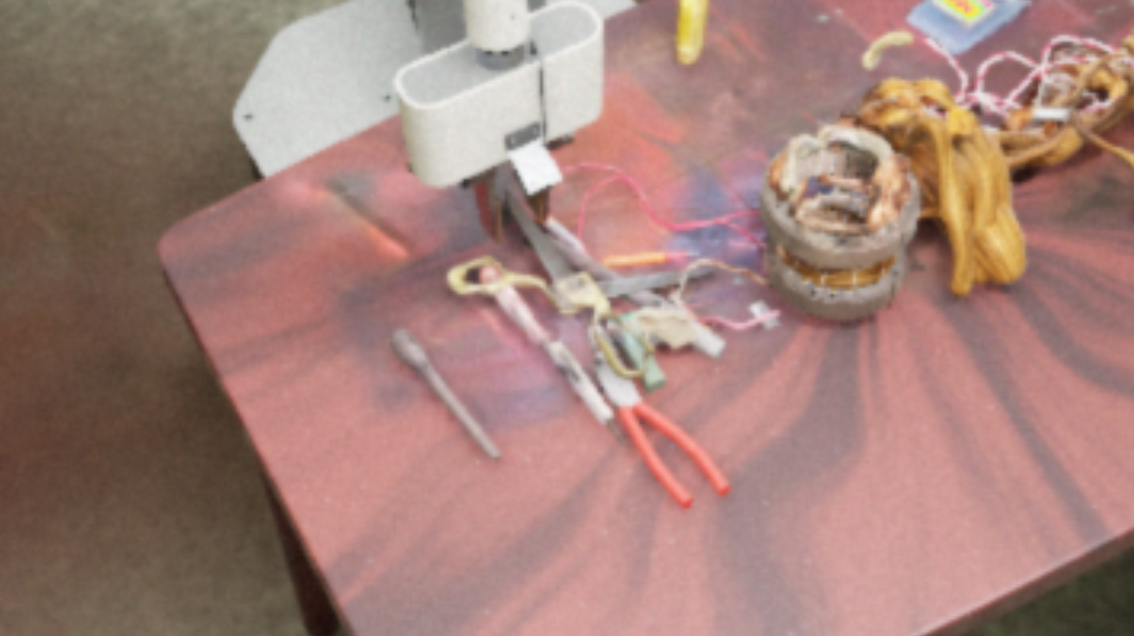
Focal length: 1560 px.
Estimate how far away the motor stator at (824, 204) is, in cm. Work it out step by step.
True size ≈ 12.9 cm
Endpoints: (766, 226), (910, 172)
Size in the image = √((910 - 766)² + (226 - 172)²) = 154 px
Depth = focal length × true size / size in the image = 1560 × 12.9 / 154 = 130.7 cm
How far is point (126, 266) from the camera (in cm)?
234.4
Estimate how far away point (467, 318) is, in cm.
135.6
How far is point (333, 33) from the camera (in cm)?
214.8
